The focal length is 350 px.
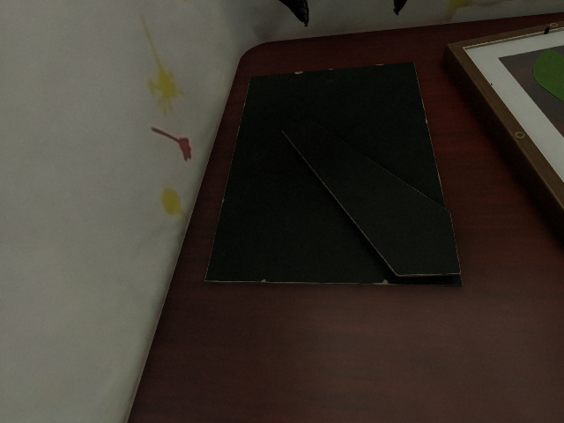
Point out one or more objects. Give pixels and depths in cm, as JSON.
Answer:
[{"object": "black back panel", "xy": [322, 151], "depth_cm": 34.7}, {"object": "white mat", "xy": [551, 145], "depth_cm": 29.3}]

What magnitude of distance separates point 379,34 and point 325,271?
353mm

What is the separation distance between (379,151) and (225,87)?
21.1 cm

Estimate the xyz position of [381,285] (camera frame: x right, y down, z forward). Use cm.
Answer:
(7.7, 5.8, 26.8)

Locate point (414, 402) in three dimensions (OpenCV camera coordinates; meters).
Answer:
(0.085, 0.122, 0.222)

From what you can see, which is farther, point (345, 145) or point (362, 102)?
point (362, 102)

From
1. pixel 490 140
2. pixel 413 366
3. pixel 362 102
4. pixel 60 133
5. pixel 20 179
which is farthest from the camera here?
pixel 362 102

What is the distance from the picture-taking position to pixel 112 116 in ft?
0.84

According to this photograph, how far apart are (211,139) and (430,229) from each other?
24.8cm

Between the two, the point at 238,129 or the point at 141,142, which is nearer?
the point at 141,142

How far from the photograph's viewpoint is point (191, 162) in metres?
0.35

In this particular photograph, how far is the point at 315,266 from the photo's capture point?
283mm

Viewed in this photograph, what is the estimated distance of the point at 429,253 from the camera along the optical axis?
0.26 m

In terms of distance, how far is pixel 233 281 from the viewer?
11.29 inches

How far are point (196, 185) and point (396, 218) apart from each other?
0.641ft

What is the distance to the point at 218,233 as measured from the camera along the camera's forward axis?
12.47 inches

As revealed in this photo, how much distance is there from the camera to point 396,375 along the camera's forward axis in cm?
23.2

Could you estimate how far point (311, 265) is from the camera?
28.4 centimetres
